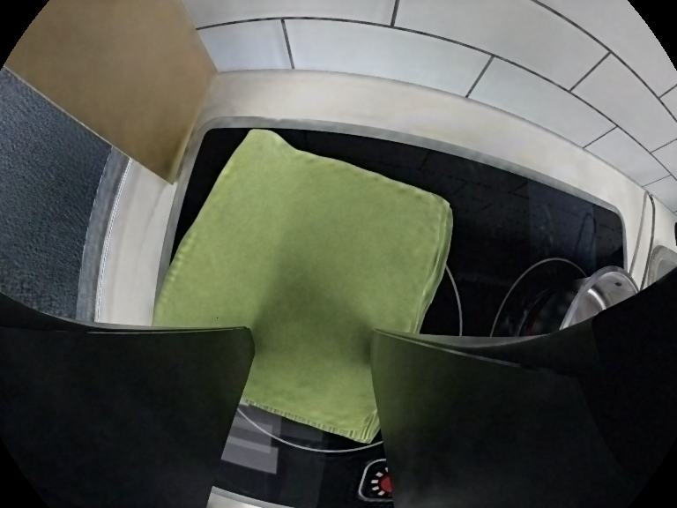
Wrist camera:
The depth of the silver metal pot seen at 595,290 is 9.7 cm.
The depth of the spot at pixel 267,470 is 8.8 cm.
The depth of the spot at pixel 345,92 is 11.5 cm.
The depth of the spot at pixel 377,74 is 11.5 cm.
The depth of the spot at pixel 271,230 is 9.4 cm.
